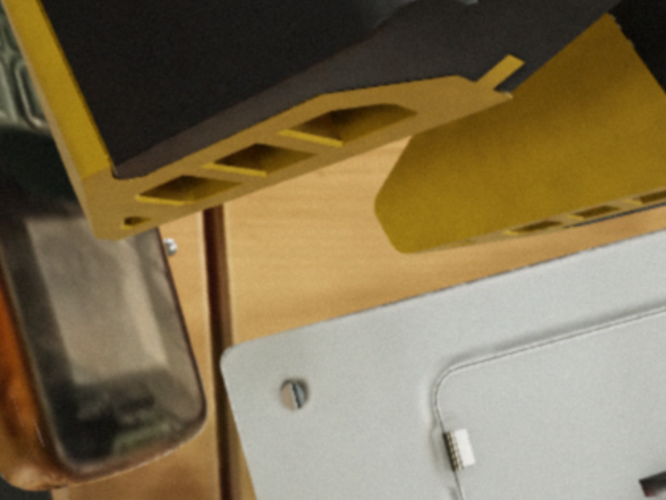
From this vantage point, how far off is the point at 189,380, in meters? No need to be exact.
0.18 m

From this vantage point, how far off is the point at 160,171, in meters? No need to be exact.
0.09 m

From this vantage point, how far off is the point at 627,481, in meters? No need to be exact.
0.26 m

